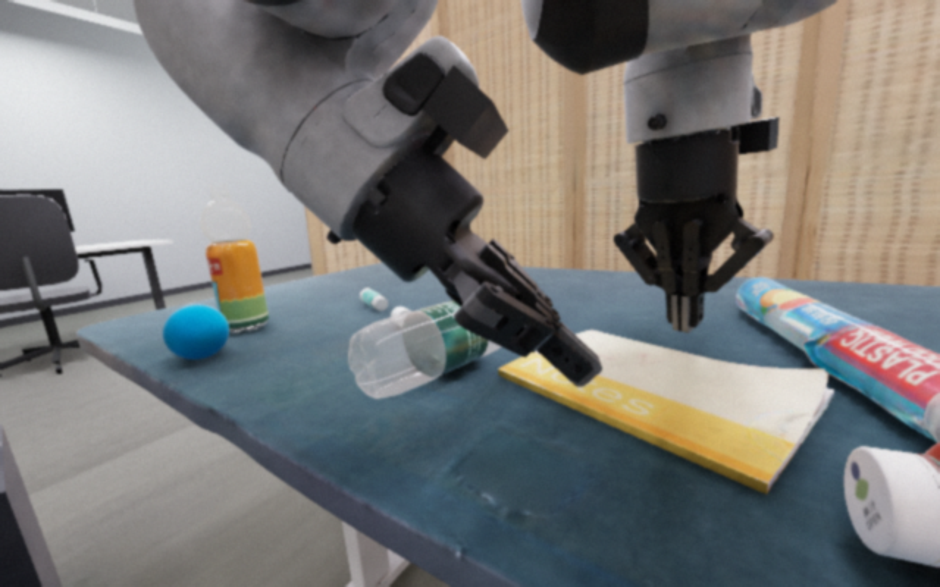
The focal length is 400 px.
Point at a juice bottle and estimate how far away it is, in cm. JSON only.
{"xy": [225, 251], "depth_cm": 52.3}
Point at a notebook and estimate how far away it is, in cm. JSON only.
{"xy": [739, 408], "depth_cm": 27.3}
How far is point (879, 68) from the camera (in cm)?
72.9
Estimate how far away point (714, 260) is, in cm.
94.2
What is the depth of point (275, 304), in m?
0.715
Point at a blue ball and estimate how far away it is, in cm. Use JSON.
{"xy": [193, 336], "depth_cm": 43.7}
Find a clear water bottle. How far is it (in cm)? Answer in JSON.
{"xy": [397, 344], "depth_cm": 31.9}
